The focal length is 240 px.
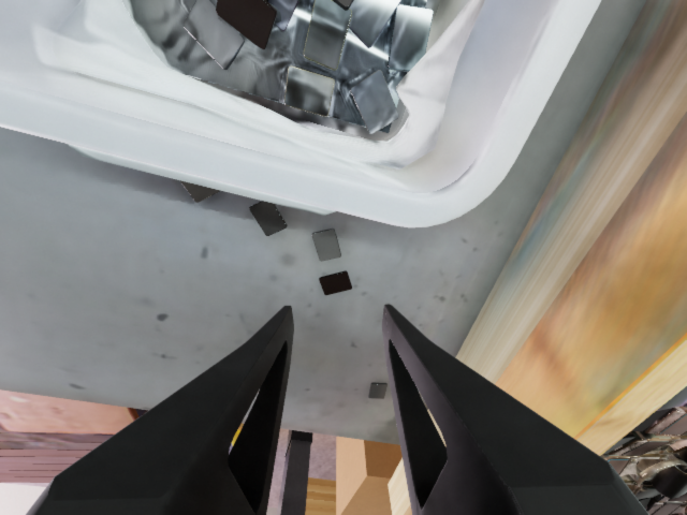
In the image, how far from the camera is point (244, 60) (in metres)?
0.096

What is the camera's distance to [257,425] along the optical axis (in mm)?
82

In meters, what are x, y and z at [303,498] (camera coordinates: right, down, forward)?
(-0.078, 0.467, 0.474)

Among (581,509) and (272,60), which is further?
(272,60)

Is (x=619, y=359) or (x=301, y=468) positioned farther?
(x=301, y=468)

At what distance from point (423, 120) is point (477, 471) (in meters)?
0.100

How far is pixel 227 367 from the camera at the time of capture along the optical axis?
0.062 meters

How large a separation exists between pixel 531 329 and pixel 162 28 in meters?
0.212

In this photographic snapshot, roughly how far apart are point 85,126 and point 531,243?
7.33 inches

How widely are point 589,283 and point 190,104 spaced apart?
0.571 feet

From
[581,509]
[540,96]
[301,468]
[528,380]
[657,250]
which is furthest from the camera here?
[301,468]

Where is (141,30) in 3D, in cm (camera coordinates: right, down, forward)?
(-8.0, -9.0, 9.7)

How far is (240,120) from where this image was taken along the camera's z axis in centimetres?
9.3

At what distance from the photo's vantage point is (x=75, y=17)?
0.277 feet

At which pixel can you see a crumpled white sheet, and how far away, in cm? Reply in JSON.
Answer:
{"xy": [90, 42], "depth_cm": 8.6}

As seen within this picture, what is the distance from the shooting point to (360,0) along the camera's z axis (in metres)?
0.087

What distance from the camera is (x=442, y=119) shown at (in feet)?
0.288

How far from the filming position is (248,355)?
0.220 feet

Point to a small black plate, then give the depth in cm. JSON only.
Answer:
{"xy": [339, 279], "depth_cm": 15.3}
